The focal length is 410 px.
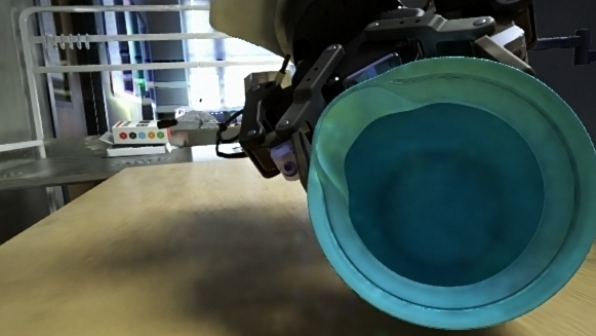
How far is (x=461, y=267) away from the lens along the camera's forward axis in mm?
205

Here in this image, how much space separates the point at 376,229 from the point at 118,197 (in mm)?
437

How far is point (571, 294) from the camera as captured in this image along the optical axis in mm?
209

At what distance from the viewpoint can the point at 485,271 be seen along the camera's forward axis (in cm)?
19.5

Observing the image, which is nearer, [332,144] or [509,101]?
[509,101]

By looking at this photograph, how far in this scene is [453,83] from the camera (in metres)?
0.16

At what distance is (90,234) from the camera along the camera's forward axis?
376 millimetres

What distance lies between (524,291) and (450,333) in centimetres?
5.6

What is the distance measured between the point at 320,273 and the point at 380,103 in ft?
0.41

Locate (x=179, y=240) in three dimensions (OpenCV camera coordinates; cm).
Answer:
(-10.0, 6.2, 34.0)

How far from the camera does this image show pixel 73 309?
225 millimetres

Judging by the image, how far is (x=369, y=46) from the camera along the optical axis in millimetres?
222

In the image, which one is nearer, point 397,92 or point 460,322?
point 460,322

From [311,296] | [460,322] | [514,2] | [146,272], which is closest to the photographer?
[460,322]

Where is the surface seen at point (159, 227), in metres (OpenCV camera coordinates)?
(-0.132, 0.058, 0.386)

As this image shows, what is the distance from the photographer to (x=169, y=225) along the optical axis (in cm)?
39.2

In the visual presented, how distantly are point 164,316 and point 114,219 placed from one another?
0.833 ft
